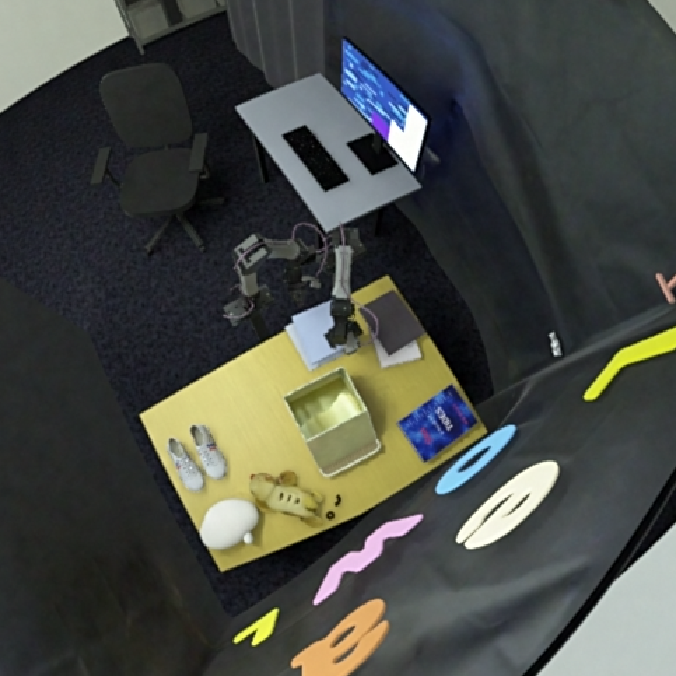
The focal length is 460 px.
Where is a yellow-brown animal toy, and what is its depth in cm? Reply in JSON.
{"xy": [286, 494], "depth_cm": 172.1}
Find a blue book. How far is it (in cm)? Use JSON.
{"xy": [444, 416], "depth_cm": 178.2}
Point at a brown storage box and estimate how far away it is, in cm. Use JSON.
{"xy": [338, 430], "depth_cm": 167.7}
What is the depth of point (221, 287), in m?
2.75
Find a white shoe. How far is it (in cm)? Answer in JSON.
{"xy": [202, 435], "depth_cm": 183.4}
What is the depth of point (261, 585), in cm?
242.7
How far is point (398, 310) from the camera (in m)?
1.86
